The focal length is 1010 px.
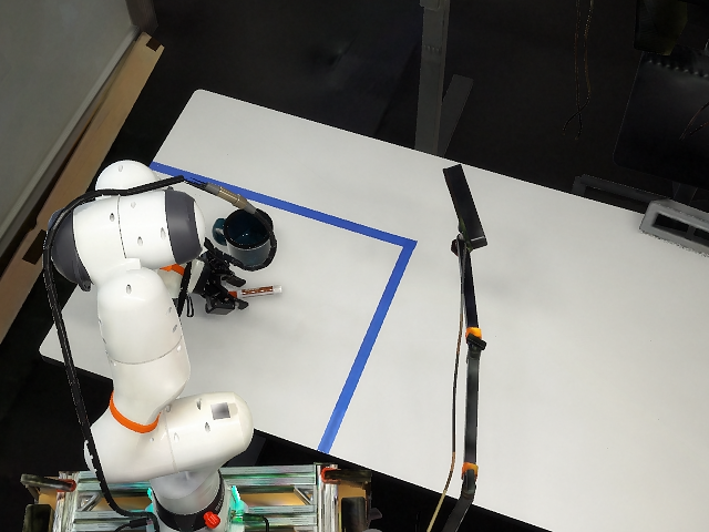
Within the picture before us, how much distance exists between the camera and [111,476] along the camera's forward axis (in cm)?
149.2

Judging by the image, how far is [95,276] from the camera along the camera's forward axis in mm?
1384

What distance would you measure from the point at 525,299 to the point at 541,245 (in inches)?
5.64

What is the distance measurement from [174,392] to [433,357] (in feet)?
2.339

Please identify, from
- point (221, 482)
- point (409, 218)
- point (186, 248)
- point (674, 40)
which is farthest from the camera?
point (674, 40)

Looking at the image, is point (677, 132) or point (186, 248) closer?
point (186, 248)

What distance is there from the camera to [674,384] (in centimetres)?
198.7

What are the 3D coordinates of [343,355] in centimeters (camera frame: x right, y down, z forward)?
(-2.1, 17.8, 202.0)

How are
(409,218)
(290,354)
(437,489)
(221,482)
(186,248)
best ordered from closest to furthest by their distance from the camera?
1. (186,248)
2. (221,482)
3. (437,489)
4. (290,354)
5. (409,218)

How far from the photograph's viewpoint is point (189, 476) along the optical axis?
1578 mm

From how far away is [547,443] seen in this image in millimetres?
1918

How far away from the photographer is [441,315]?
207.1cm

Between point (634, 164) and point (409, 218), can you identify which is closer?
point (409, 218)

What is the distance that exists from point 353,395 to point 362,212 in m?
0.441

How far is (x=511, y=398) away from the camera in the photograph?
1.969m

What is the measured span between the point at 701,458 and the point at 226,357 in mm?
934

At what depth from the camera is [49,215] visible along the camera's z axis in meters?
3.109

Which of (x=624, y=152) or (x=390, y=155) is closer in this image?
(x=390, y=155)

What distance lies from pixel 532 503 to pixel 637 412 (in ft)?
0.939

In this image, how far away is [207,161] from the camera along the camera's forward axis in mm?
2289

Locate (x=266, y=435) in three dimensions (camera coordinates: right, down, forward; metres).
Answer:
(-0.169, 0.324, 1.937)

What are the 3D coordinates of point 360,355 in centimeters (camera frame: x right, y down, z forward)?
(1.2, 17.8, 202.0)

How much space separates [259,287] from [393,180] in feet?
1.339
